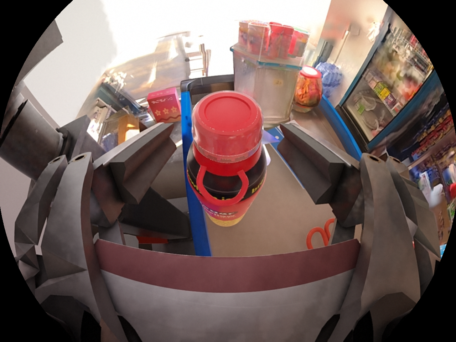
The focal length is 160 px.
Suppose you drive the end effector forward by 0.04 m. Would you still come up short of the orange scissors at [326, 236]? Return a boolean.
True
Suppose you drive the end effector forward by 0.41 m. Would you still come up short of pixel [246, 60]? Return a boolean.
False
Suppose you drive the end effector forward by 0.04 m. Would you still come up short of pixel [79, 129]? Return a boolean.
True
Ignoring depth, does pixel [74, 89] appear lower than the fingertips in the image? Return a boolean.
False.
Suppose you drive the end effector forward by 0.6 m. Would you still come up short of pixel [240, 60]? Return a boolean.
False
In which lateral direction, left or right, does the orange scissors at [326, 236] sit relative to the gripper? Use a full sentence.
With respect to the fingers, the orange scissors at [326, 236] is located on the right.
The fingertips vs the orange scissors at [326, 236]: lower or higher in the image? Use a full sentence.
The fingertips are higher in the image.
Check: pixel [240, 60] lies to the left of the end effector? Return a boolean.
False
